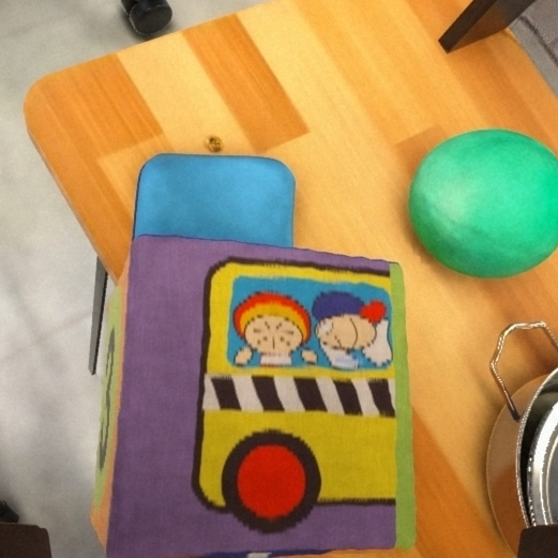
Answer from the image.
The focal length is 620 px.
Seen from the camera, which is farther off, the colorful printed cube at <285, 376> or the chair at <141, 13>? The chair.
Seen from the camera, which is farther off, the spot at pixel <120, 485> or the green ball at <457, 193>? The green ball at <457, 193>.
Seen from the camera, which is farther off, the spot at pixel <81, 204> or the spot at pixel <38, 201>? The spot at pixel <38, 201>.
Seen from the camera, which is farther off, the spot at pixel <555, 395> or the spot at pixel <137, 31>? The spot at pixel <137, 31>.
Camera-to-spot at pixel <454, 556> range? Around 240mm.
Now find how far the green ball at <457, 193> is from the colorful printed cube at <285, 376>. Around 113mm.
